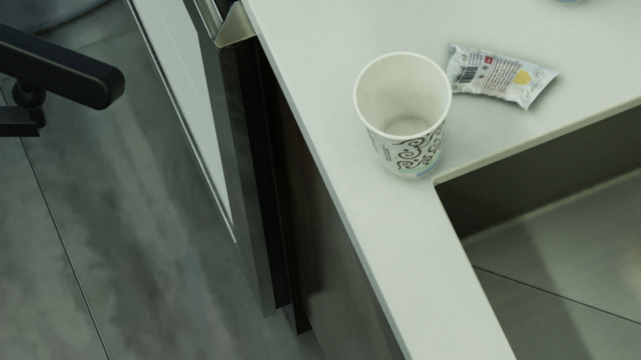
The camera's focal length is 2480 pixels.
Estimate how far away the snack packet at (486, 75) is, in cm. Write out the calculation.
Physical size ≈ 9.4 cm
Endpoints: (447, 65), (542, 90)
Apparent size = √((542 - 447)² + (90 - 65)²) = 98 px
Distance = focal length × physical size / apparent size = 2480 × 9.4 / 98 = 237.9 cm
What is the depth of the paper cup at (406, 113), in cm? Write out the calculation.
Physical size ≈ 8.4 cm
Endpoints: (367, 132), (452, 92)
Apparent size = √((452 - 367)² + (132 - 92)²) = 94 px
Distance = focal length × physical size / apparent size = 2480 × 8.4 / 94 = 221.6 cm
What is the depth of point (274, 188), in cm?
277.7
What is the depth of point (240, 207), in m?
2.820
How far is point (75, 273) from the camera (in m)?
3.223
